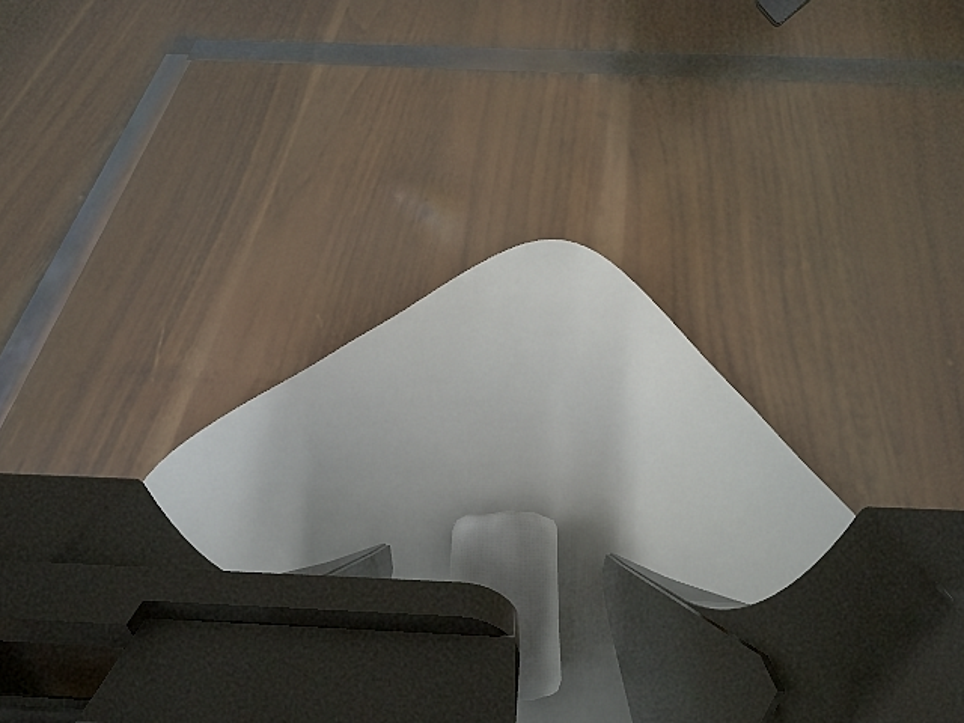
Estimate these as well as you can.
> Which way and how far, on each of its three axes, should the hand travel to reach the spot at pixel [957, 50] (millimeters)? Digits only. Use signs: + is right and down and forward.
(+234, -140, +222)
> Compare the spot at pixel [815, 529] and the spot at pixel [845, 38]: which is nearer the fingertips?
spot at pixel [815, 529]
